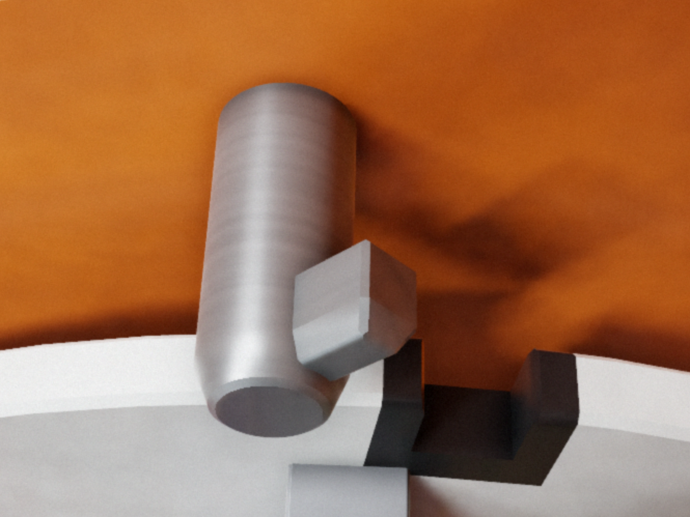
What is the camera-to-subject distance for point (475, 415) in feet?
0.28

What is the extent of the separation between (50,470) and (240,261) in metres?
0.03

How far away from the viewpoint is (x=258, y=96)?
72 millimetres

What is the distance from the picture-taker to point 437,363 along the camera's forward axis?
9.7 cm

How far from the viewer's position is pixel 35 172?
79 mm

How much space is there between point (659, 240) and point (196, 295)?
3.1cm

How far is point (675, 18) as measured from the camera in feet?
0.22

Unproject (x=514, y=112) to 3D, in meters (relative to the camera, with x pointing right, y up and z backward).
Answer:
(0.009, 0.008, -0.074)

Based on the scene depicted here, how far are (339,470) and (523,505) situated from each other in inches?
0.54

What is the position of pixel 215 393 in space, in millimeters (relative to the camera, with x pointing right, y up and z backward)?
(-6, -7, -64)

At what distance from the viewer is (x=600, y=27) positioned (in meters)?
0.07

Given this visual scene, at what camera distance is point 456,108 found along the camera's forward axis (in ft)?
0.24

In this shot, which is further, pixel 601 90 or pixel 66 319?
pixel 66 319

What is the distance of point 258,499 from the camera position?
9.0cm

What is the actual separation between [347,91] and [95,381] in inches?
0.95

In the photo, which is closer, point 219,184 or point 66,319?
point 219,184

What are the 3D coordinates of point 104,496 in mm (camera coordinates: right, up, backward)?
(-17, -17, -91)

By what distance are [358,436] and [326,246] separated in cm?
1.9

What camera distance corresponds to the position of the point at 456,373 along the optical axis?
98mm
